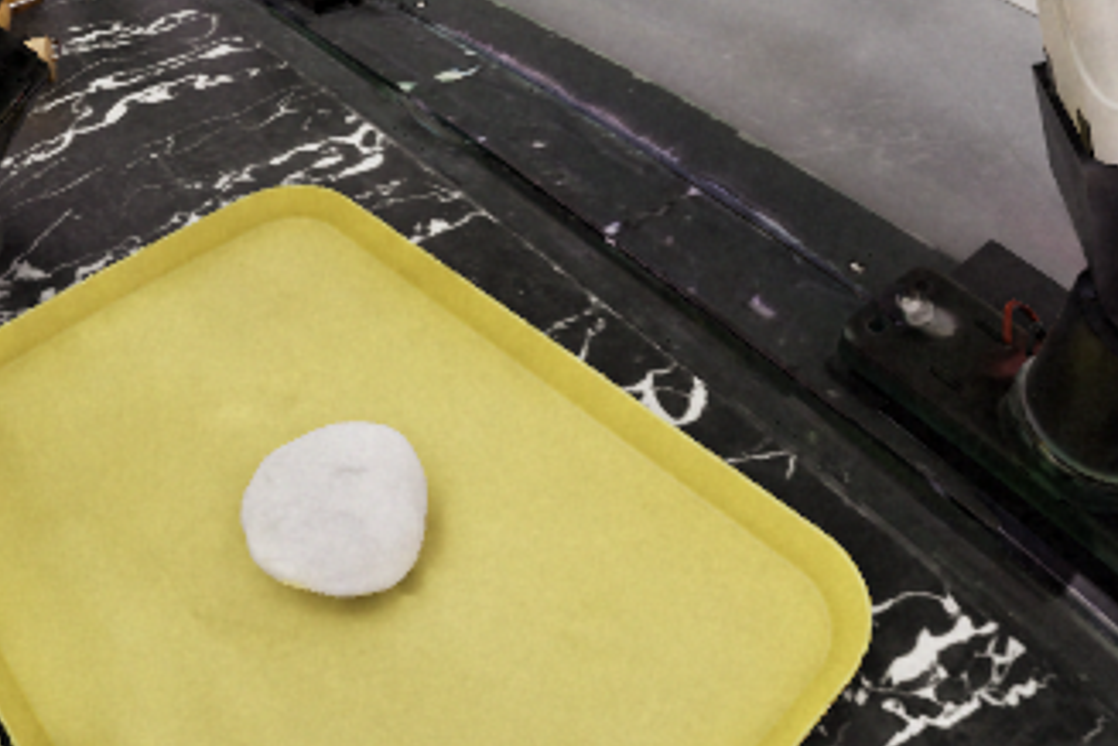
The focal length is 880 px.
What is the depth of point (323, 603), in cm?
25.1
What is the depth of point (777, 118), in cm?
47.3
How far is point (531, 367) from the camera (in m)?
0.32
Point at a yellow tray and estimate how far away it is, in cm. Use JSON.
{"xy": [531, 641], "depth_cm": 24.5}
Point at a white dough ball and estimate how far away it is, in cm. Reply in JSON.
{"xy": [340, 480], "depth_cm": 25.7}
